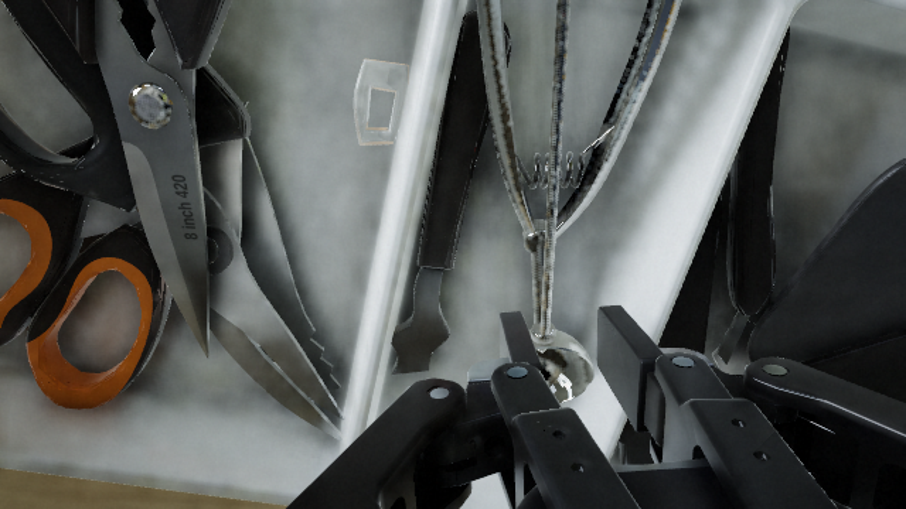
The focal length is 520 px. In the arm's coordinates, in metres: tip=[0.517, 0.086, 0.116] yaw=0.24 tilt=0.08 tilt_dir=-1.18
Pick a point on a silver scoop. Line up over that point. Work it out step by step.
Silver scoop: pixel (554, 355)
Going straight down, the gripper lands at: (534, 285)
Gap right in the picture ≈ 0.012 m
Gap up in the picture ≈ -0.045 m
Picture right, in the arm's axes = (cos(yaw), sin(yaw)) = (cos(0.24), sin(0.24)) = (0.971, 0.238)
Picture up, in the arm's axes = (-sin(yaw), cos(yaw)) = (-0.238, 0.971)
Move = gap right · picture right + gap up · picture up = 0.012 · (0.971, 0.238) + (-0.045) · (-0.238, 0.971) = (0.022, -0.041) m
New position = tip + move = (0.517, 0.086) + (0.022, -0.041) = (0.539, 0.045) m
Distance to move = √(0.022² + (-0.041)²) = 0.047 m
Lined up before moving (within 0.02 m)? 0.047 ≥ 0.02, so no
